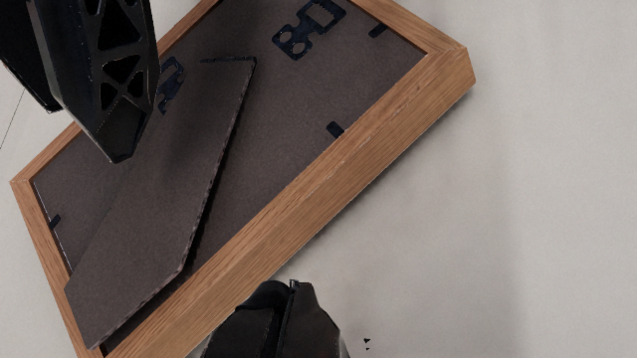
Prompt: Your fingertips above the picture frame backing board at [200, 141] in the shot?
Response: no

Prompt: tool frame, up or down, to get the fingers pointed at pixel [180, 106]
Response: down

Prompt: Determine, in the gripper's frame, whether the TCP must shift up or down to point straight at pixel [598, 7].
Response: up

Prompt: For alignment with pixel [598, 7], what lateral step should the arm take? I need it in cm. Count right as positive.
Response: +10.9

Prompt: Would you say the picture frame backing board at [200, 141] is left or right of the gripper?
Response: left

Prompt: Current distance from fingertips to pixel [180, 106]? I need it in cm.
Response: 14.0

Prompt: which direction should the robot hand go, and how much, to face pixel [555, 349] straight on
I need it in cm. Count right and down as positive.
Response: +7.6, +5.7

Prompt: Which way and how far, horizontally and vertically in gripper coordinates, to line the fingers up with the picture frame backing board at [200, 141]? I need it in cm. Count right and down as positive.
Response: -3.8, +2.6

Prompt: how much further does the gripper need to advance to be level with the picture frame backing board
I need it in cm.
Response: 11.0

